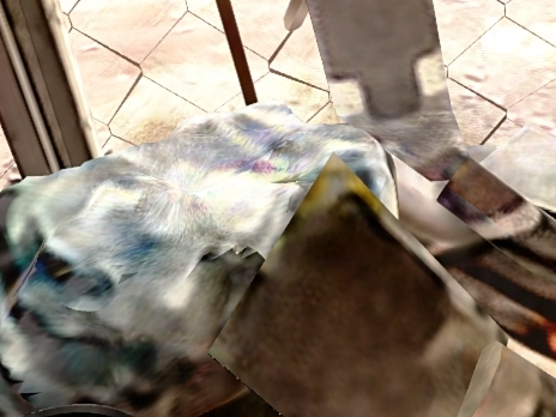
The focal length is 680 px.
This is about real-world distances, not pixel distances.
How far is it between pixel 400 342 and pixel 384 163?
0.399 feet

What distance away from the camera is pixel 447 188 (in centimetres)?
33.5

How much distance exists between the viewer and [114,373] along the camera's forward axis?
0.258 meters

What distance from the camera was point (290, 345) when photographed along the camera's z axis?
244 millimetres

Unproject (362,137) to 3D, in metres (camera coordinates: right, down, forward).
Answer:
(0.044, -0.036, 0.353)

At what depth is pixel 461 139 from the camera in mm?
359

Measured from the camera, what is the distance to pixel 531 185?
368mm

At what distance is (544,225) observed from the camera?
1.052ft

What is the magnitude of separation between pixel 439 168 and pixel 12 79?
0.851m

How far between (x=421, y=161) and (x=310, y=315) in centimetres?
13.7

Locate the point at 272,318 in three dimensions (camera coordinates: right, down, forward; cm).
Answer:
(-0.2, 4.0, 25.0)

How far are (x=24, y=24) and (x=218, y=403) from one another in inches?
35.45

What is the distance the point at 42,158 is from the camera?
43.19 inches

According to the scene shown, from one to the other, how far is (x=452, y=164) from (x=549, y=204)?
56mm

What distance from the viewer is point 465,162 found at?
0.336 m

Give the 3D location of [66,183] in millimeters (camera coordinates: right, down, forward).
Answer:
(-102, -11, 336)

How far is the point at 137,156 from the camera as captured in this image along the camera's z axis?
353mm
